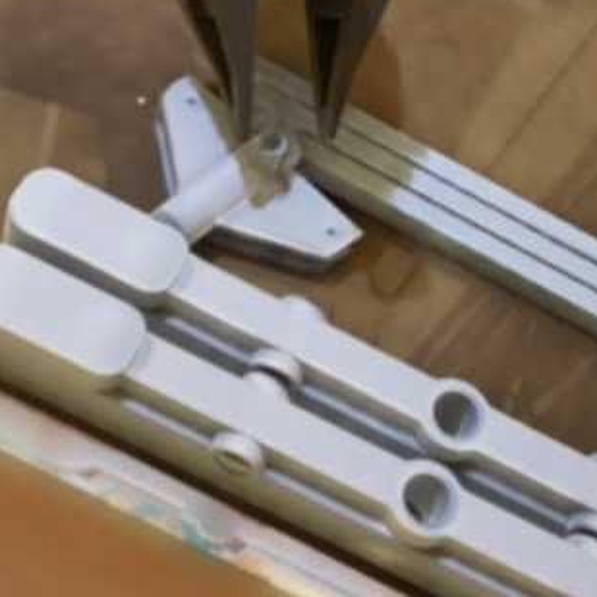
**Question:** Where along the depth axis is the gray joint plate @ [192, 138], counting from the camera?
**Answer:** 23.6 inches.

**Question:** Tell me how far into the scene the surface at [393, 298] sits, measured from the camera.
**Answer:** 24.0 inches.

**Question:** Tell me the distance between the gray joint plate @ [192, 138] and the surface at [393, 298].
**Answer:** 5.1 inches.

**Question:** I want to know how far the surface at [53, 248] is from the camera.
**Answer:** 20.4 inches.

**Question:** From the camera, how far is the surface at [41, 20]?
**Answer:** 24.8 inches.

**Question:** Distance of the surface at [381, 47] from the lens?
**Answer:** 27.1 inches.

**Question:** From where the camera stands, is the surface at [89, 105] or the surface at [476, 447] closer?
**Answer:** The surface at [476, 447].

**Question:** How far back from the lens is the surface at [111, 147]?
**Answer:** 23.8 inches.

